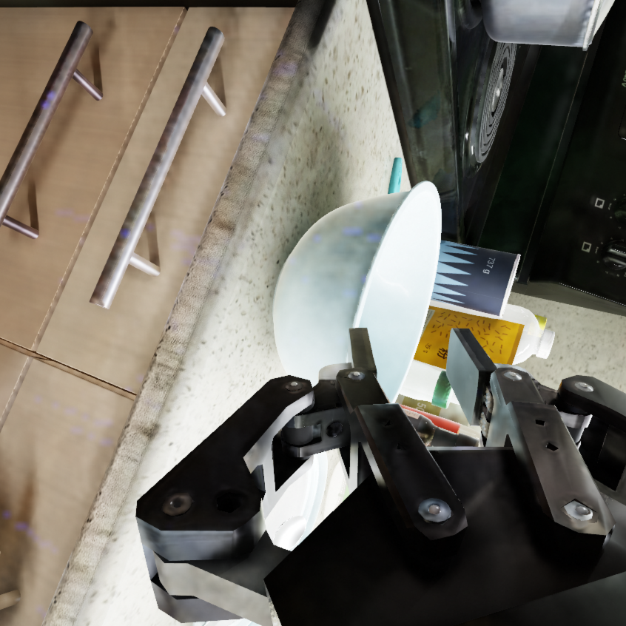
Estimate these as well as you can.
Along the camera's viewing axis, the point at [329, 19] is 28.1 centimetres out.
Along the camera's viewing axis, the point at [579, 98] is 72.4 centimetres out.
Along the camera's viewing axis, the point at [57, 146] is 39.3 centimetres out.
